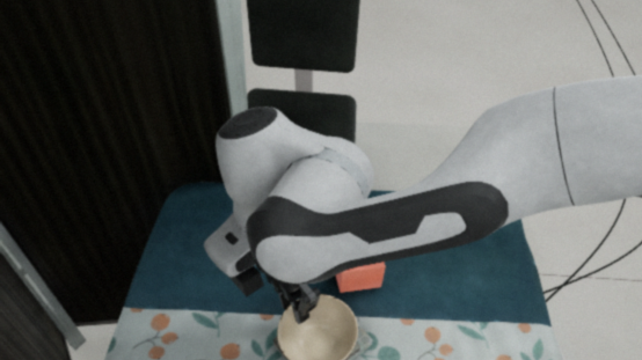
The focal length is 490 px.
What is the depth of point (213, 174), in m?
1.014
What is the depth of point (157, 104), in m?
0.871
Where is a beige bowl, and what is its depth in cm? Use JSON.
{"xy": [320, 333], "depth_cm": 76.4}
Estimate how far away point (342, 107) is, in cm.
158.9
